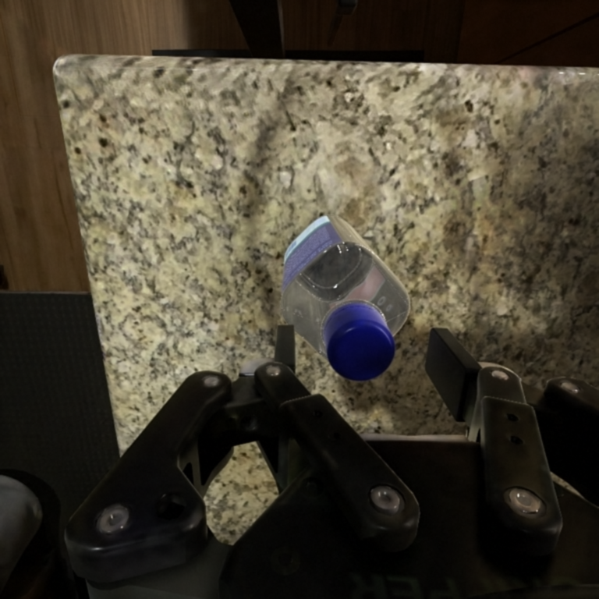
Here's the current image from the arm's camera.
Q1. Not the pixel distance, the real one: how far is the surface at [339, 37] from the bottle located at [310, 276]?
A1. about 112.6 cm

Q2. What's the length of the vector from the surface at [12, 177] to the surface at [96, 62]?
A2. about 117.5 cm

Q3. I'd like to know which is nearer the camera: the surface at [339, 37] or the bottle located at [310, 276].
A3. the bottle located at [310, 276]

